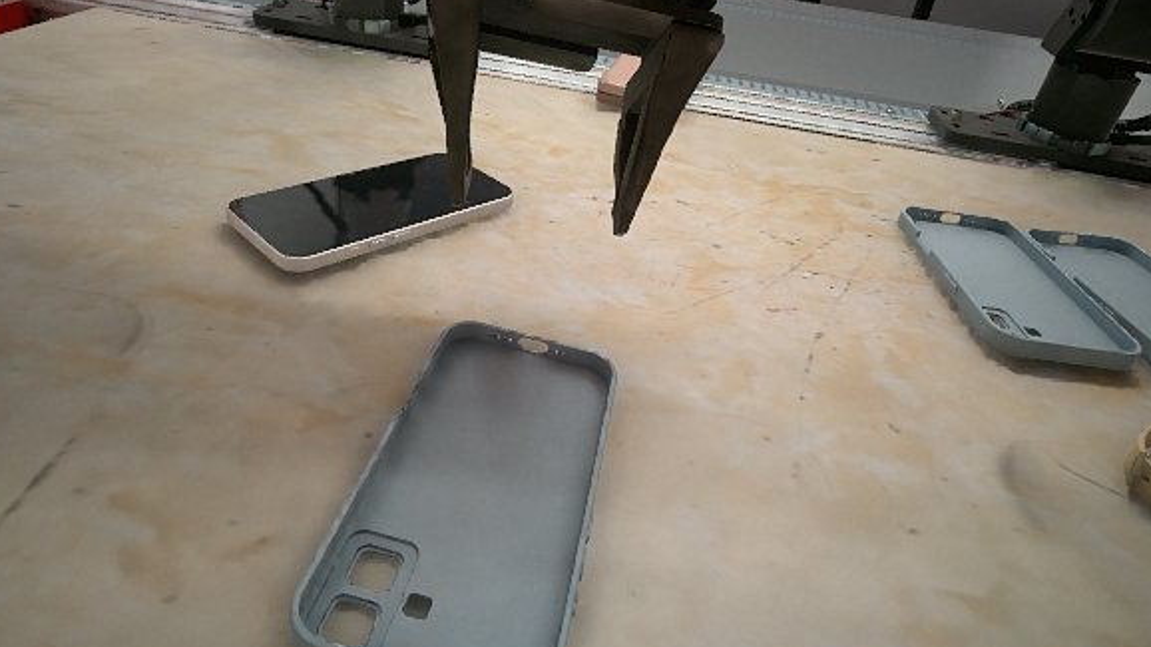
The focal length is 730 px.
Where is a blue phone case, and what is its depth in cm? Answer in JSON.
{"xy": [451, 462], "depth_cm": 25.3}
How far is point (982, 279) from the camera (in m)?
0.412
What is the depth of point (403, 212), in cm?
38.8
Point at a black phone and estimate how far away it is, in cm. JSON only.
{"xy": [339, 233], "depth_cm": 36.0}
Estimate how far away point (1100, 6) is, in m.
0.531
